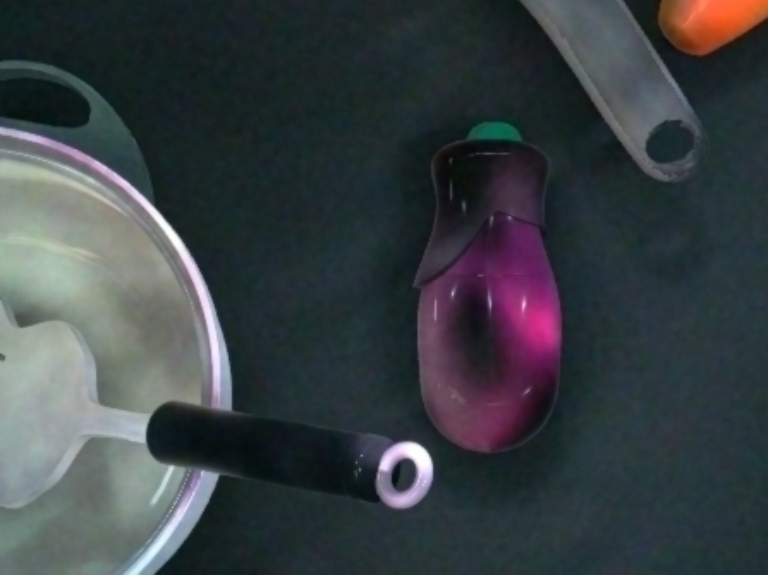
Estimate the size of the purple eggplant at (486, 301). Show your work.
Actual size ≈ 7.6 cm
Opposite edges: (473, 129), (498, 451)
Apparent size = √((498 − 473)² + (451 − 129)²) = 323 px
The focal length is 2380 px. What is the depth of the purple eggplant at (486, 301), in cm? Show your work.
Depth = focal length × actual size / apparent size = 2380 × 7.6 / 323 = 56.0 cm
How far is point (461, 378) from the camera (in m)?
0.54
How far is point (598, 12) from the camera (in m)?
0.55
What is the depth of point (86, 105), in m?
0.58
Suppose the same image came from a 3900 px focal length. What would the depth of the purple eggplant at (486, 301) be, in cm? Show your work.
Depth = focal length × actual size / apparent size = 3900 × 7.6 / 323 = 91.8 cm
